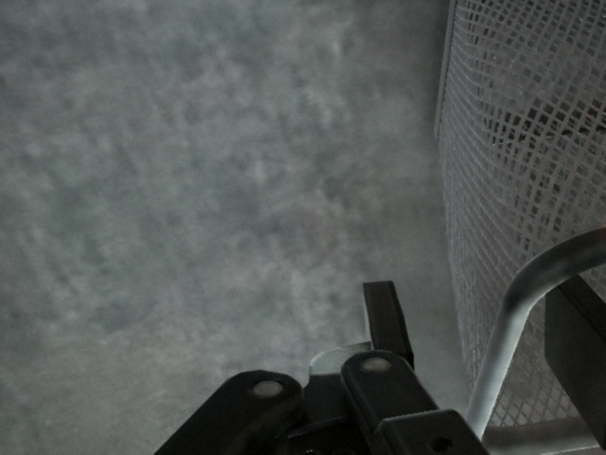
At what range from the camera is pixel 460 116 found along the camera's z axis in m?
0.195

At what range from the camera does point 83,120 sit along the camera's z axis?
0.214m

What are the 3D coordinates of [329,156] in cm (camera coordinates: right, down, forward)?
(0.9, -2.4, 24.7)

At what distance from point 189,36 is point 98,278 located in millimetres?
92

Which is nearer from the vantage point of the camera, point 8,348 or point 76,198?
point 76,198

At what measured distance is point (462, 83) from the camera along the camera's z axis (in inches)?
7.51

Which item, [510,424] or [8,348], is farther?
[510,424]

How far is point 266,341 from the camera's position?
274 mm

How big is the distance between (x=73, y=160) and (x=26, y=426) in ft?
0.380

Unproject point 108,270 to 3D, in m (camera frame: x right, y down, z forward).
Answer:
(-0.066, 0.015, 0.246)

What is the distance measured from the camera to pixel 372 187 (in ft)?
0.856

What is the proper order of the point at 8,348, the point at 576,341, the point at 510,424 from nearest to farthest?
the point at 576,341 → the point at 8,348 → the point at 510,424

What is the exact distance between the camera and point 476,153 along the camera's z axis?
0.173 meters

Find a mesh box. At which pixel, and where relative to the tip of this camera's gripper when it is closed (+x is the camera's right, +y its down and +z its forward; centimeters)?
(523, 46), offset (1.3, -6.3, 0.0)

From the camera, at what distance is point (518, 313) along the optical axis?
0.133 meters

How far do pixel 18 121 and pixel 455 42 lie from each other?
0.128m

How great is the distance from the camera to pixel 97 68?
8.03 inches

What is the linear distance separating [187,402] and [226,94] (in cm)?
12.9
